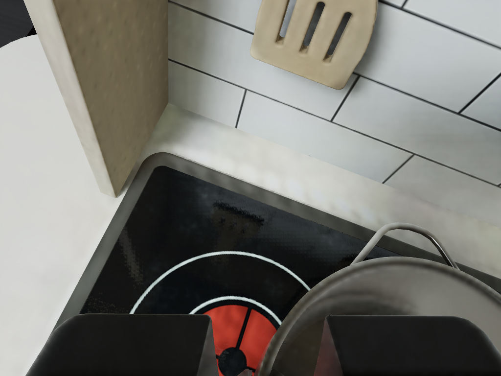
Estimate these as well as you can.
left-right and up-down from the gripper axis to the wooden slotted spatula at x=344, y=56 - Right by 3.1 cm; up by 11.2 cm.
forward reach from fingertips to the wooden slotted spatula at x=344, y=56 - 4.8 cm.
